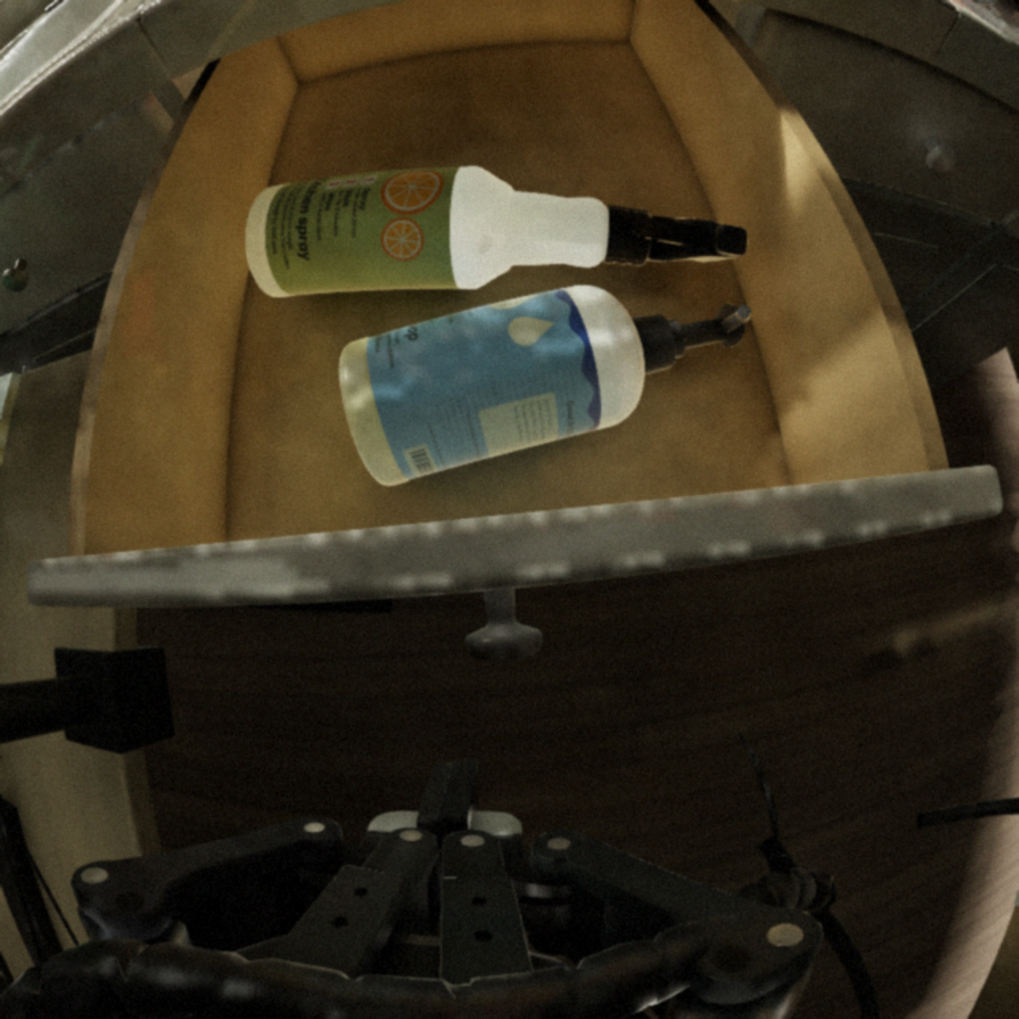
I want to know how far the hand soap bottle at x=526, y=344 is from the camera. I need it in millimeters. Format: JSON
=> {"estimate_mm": 184}
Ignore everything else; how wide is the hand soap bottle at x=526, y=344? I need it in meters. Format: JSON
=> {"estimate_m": 0.063}
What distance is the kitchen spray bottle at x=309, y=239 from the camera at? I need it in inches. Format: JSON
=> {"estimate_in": 8.2}
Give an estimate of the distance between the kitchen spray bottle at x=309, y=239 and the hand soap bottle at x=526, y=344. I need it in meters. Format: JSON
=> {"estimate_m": 0.129}
